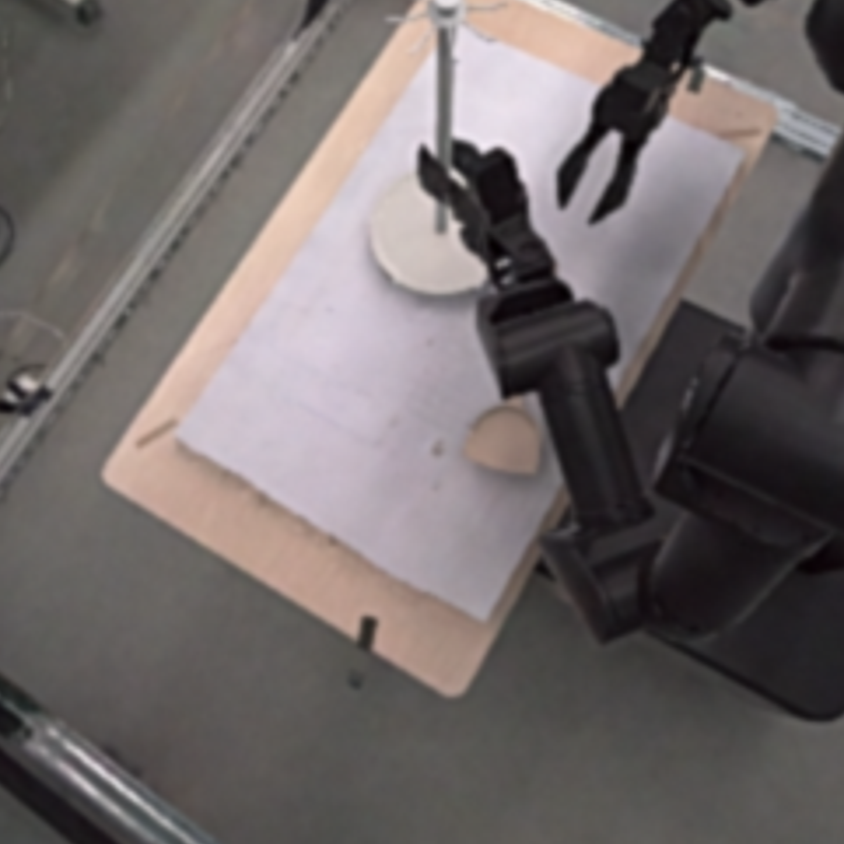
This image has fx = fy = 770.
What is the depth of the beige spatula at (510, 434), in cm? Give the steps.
Actual size ≈ 9.4 cm
Opposite edges: (470, 434), (539, 434)
Apparent size = 539 − 470 = 69 px
Depth = focal length × actual size ÷ apparent size = 770 × 9.4 ÷ 69 = 104.9 cm
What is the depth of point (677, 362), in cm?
139.6
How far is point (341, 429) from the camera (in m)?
1.079
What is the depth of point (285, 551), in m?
1.065
